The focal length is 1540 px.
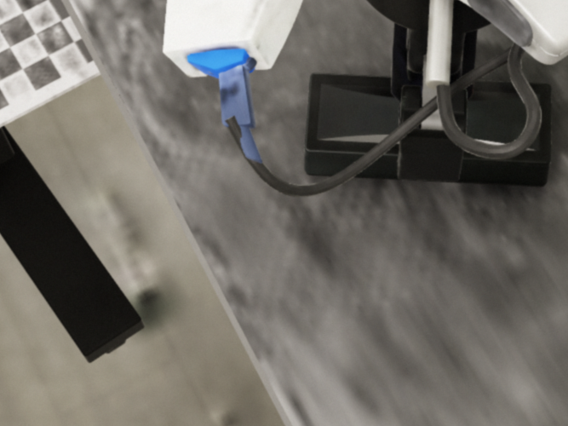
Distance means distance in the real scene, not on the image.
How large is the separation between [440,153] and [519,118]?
125mm

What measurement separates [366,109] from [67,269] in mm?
960

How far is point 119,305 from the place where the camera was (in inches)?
64.91

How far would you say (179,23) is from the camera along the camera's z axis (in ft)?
1.85

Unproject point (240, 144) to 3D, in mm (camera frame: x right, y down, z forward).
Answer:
(-16, -25, 556)

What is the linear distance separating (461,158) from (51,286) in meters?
1.08

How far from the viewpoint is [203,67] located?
0.56m

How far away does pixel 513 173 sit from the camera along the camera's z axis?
752mm

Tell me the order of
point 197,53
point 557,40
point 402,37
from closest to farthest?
point 557,40 < point 197,53 < point 402,37

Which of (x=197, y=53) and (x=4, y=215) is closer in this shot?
(x=197, y=53)

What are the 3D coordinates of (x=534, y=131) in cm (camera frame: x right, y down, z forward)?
(8.7, -2.8, 53.3)

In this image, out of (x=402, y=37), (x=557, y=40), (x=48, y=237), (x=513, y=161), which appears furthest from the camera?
(x=48, y=237)

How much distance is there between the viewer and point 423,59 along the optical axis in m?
0.63

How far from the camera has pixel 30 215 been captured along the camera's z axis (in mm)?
1699

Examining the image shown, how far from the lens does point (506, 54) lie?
57.6 centimetres

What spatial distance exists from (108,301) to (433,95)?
3.500 feet

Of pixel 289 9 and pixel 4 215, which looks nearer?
pixel 289 9

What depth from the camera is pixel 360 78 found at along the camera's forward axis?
76.2 cm

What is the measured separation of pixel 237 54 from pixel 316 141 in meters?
0.20

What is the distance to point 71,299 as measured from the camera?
1655 millimetres

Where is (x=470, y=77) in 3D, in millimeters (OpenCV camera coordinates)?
(70, -51, 578)

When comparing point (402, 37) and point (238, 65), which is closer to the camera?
point (238, 65)

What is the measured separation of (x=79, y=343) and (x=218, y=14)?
1.11 meters
